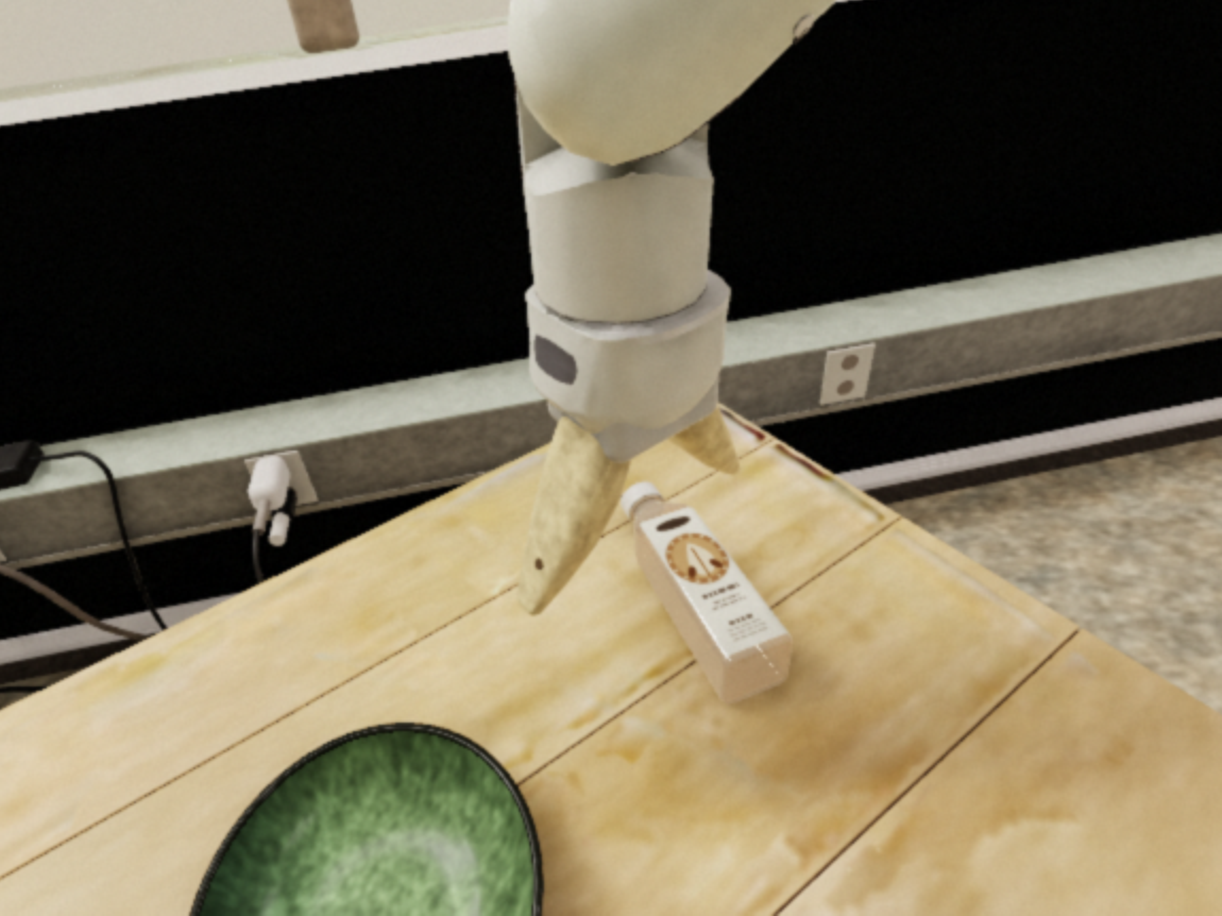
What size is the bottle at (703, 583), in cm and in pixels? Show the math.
Actual size ≈ 18.7 cm
Edge pixels: (650, 495), (768, 688)
Size in pixels = sqrt((768 - 650)^2 + (688 - 495)^2) = 226 px
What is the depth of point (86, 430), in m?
0.97
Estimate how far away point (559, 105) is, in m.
0.22
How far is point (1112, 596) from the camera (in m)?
1.05
